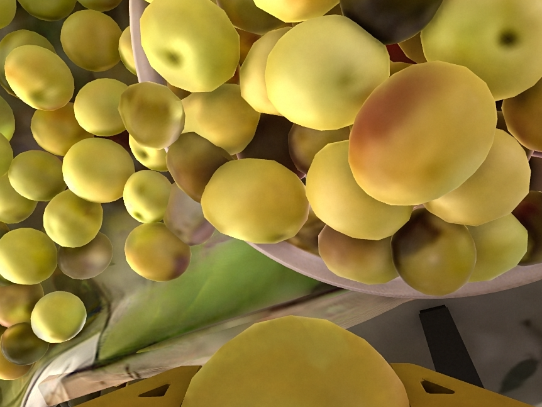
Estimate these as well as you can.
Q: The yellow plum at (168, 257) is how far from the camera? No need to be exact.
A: 29cm
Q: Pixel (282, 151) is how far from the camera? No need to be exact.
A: 21cm
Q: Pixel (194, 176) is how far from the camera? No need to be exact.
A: 19cm
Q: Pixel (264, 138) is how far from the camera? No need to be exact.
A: 21cm
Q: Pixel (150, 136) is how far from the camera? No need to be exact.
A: 17cm
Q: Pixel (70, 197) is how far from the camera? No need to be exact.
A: 29cm
